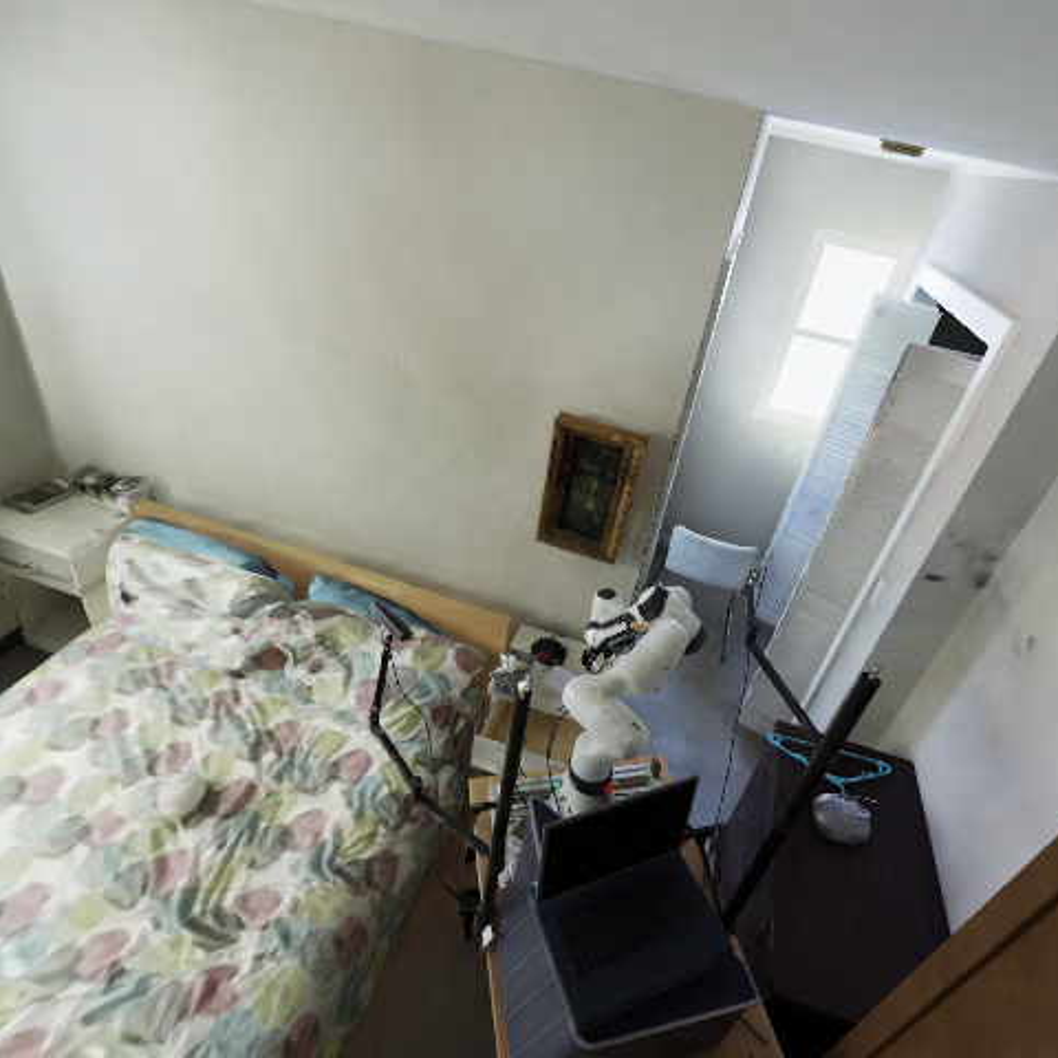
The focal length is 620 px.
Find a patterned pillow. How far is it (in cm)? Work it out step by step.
Position in the image: (144, 591)
Edges: (106, 576), (266, 631)
Span in the image = √((266 - 106)² + (631 - 576)²) = 169 px
Actual span ≈ 67.1 cm
Distance from the camera = focal length × actual span / span in the image = 620 × 67.1 / 169 = 246.2 cm
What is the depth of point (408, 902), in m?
2.000
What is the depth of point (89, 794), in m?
1.885
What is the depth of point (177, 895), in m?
1.735
